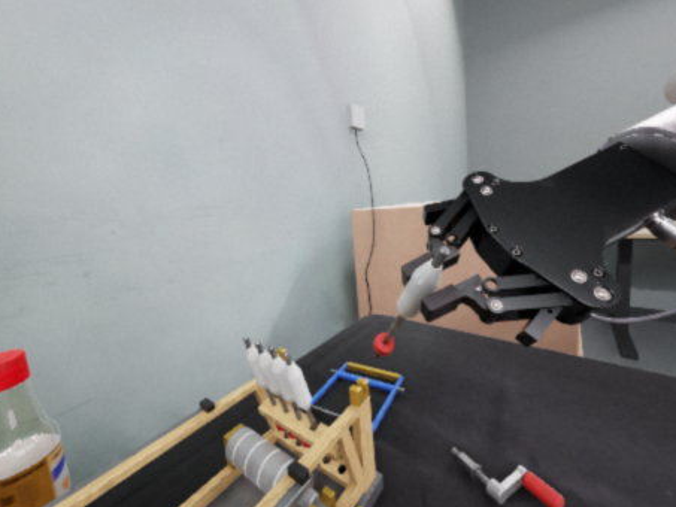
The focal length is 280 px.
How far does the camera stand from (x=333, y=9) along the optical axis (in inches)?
38.06

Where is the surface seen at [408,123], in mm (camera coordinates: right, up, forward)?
(409, 743, 1487)

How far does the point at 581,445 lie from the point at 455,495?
15.0cm

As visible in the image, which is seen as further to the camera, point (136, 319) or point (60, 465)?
point (136, 319)

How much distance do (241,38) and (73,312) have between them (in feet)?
2.367

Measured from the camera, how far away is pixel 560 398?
352 millimetres

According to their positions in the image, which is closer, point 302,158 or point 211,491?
point 211,491

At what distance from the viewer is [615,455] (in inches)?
10.83

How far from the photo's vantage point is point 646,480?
25.0cm

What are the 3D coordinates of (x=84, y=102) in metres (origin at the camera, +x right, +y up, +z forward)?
(-0.437, 0.270, 0.490)

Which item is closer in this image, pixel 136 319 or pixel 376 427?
pixel 376 427

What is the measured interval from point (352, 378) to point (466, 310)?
484 mm

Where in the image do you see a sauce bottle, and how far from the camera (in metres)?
[8,400], 0.236 metres

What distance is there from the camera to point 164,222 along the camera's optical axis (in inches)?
23.71

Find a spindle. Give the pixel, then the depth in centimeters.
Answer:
(411, 306), 14.4 centimeters

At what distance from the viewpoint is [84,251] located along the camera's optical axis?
51.0cm

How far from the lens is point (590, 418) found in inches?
12.56

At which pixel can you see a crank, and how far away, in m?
[542,491], 0.241 m

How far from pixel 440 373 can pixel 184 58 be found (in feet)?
2.650

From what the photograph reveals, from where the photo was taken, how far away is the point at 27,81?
439mm
